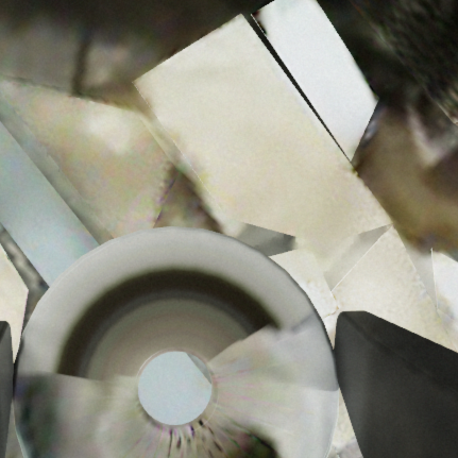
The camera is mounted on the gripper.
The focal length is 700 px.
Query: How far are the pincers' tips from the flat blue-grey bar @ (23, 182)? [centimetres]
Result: Distance from the claw tips to the flat blue-grey bar @ (23, 182) is estimated at 10.2 cm.
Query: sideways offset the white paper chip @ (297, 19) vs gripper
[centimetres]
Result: Lining my fingers up with the white paper chip @ (297, 19) takes a sideways move of 4.6 cm right.
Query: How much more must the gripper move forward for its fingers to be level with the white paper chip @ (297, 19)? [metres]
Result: Moving straight along its axis, the tool tip reaches the level of the white paper chip @ (297, 19) after 0.106 m.
